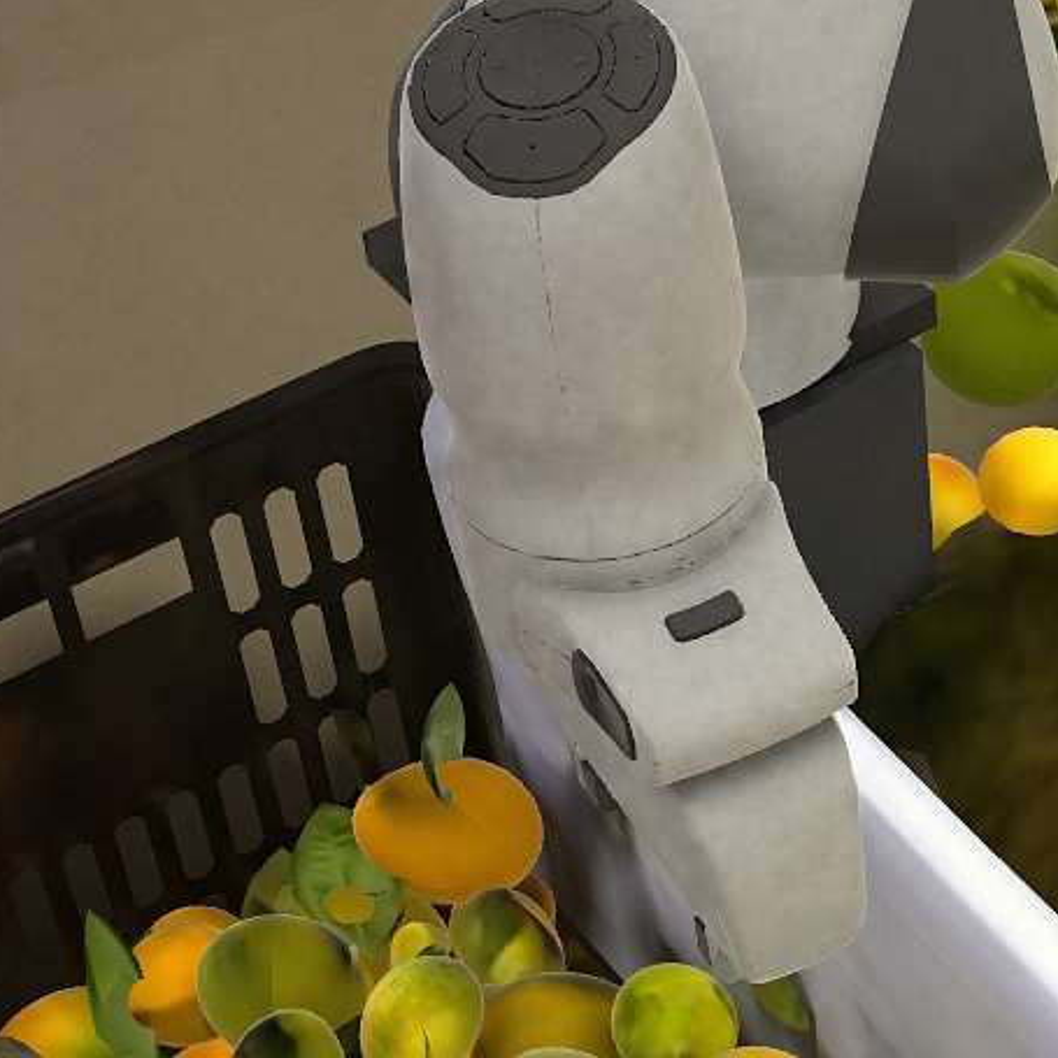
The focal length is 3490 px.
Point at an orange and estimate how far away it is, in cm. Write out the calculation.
Location: (463, 835)
Endpoints: (290, 865), (492, 762)
Apparent size = √((492 − 290)² + (865 − 762)²) = 227 px
Actual size ≈ 9.2 cm
Depth = focal length × actual size / apparent size = 3490 × 9.2 / 227 = 141.4 cm
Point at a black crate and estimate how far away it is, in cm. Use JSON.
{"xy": [87, 759], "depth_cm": 137.2}
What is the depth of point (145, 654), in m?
1.36
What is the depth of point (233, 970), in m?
1.33
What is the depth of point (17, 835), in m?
1.37
